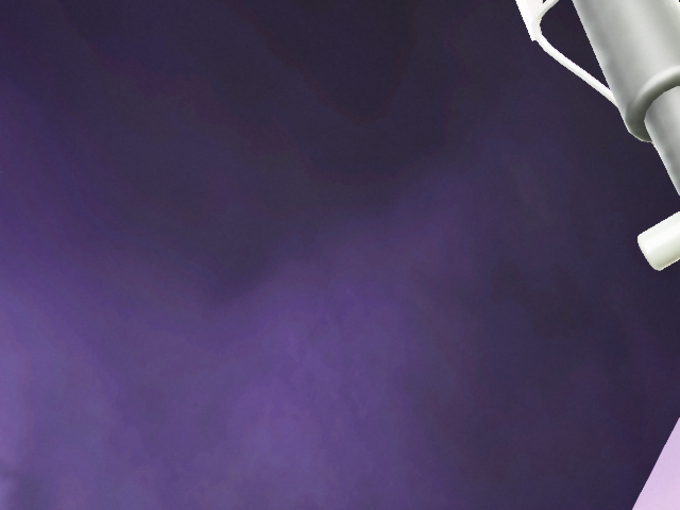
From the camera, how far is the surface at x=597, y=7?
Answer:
approx. 0.688 metres
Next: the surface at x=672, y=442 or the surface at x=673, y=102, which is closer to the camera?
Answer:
the surface at x=673, y=102
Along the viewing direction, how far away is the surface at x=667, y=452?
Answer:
approx. 1.438 metres
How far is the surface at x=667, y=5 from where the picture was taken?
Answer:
approx. 0.673 metres
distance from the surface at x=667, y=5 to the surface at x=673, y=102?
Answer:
approx. 0.057 metres
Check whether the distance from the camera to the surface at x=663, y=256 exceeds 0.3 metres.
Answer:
yep
